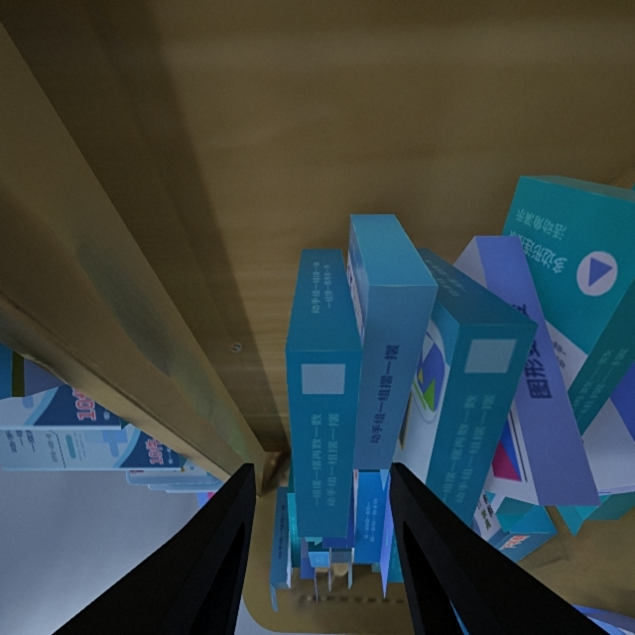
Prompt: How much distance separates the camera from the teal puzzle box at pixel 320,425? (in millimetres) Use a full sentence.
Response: The distance between the lens and the teal puzzle box at pixel 320,425 is 119 mm.

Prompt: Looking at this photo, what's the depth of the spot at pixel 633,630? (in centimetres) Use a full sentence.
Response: The z-distance from the camera to the spot at pixel 633,630 is 15 cm.

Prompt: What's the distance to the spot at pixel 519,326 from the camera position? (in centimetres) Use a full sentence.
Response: The distance between the lens and the spot at pixel 519,326 is 10 cm.

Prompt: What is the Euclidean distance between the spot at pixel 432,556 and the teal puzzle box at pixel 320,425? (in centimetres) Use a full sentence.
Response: The vector from the spot at pixel 432,556 to the teal puzzle box at pixel 320,425 has a length of 6 cm.

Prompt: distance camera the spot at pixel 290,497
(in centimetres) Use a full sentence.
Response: In this image, the depth of the spot at pixel 290,497 is roughly 45 cm.

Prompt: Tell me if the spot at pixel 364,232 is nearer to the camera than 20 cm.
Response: Yes

